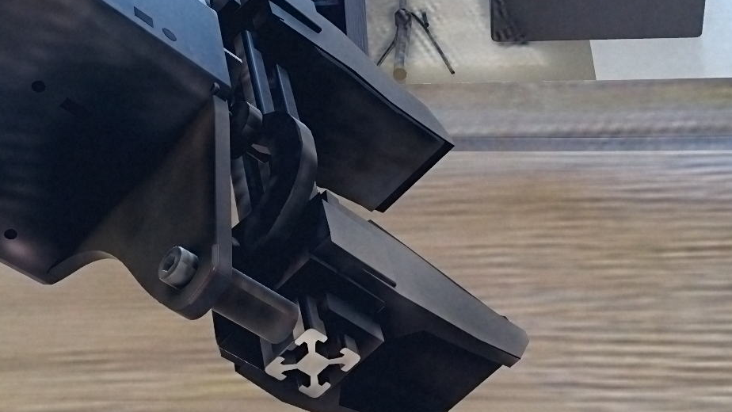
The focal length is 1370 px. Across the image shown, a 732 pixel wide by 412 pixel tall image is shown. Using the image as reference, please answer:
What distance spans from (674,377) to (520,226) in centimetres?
7.8

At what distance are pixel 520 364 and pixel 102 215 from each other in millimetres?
180

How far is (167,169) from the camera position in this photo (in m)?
0.21

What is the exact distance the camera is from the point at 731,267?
398 mm

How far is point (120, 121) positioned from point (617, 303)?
0.706 feet

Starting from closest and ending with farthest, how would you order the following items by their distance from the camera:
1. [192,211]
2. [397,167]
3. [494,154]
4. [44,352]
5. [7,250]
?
[192,211]
[7,250]
[397,167]
[44,352]
[494,154]

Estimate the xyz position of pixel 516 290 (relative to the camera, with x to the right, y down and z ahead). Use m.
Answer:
(0.043, 0.024, 0.395)

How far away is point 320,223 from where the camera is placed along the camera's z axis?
0.641 feet

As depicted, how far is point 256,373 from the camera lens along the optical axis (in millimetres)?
206

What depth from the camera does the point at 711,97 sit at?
0.46 m

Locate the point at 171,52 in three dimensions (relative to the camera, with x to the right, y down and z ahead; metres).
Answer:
(-0.029, -0.023, 0.204)

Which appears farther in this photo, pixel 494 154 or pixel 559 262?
pixel 494 154

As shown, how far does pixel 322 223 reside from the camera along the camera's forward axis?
19.5 centimetres

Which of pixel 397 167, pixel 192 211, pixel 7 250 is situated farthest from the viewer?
pixel 397 167

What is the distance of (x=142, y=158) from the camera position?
211 millimetres

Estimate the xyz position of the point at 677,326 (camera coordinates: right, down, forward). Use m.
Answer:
(0.086, 0.034, 0.379)

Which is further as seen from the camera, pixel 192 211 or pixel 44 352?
pixel 44 352

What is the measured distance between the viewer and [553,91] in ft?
1.55

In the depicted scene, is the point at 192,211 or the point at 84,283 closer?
the point at 192,211

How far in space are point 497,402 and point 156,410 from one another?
9.0 cm

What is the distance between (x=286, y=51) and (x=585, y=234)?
186 mm

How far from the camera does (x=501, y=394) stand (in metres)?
0.36

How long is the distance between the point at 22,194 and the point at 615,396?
195 mm
